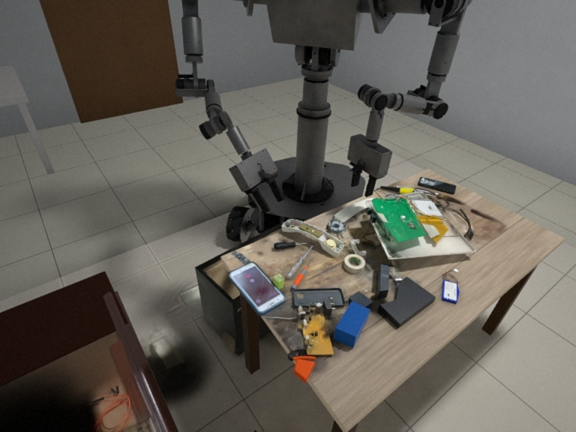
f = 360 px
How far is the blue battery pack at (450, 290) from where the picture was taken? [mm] 981 millimetres
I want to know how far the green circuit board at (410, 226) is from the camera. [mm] 1054 millimetres
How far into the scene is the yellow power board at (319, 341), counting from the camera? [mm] 847 millimetres
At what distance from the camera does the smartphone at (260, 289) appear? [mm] 961 millimetres
